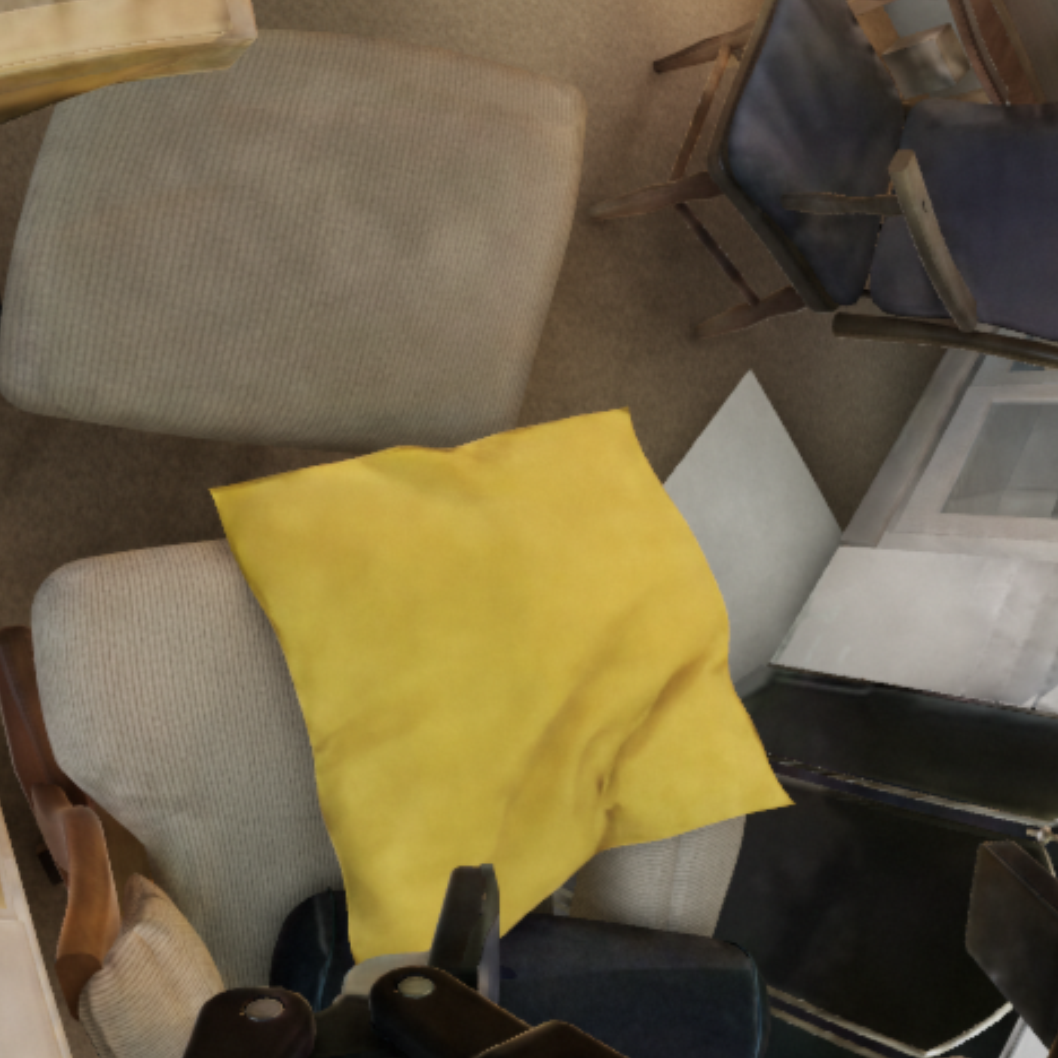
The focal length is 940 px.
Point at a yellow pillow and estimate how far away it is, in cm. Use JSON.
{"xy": [444, 629], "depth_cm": 68.7}
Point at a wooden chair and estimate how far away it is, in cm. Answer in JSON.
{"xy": [812, 184], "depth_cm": 118.3}
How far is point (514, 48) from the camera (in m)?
1.295
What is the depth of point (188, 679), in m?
0.664
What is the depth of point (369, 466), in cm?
69.4
